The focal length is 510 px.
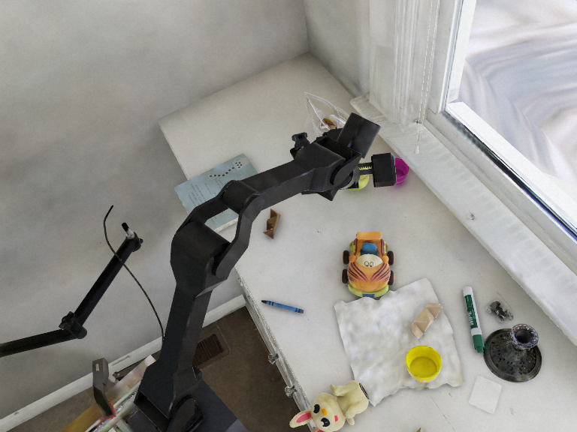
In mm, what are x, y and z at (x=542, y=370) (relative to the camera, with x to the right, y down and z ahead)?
(425, 258, 853)

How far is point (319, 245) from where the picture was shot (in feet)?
3.433

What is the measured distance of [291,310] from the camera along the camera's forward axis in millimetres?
965

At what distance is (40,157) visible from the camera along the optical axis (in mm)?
1246

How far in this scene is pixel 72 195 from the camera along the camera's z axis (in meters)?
1.371

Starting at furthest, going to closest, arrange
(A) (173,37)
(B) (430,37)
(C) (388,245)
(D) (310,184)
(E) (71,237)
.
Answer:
(E) (71,237) → (A) (173,37) → (C) (388,245) → (B) (430,37) → (D) (310,184)

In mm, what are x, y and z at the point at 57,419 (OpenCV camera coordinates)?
(-904, 798, 1996)

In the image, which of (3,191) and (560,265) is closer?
(560,265)

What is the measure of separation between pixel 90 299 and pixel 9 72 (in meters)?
0.507

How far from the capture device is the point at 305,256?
1036mm

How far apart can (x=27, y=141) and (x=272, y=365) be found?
1.253m

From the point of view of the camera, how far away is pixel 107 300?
1.749 metres

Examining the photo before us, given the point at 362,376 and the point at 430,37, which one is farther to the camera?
the point at 430,37

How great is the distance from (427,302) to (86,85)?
88.7cm

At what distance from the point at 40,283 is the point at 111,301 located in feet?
0.911

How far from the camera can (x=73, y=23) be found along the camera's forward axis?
3.490 feet

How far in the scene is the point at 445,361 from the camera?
0.873 meters

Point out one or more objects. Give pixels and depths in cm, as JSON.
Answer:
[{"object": "white flat rectangle", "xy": [482, 396], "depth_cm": 83.9}, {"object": "light brown angular block", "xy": [427, 316], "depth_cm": 89.8}, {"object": "green white marker", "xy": [466, 290], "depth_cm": 93.4}, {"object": "black candlestick", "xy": [520, 337], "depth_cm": 82.8}, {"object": "yellow cup", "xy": [427, 360], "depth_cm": 87.1}, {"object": "clear plastic bag", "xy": [315, 121], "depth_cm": 112.6}]
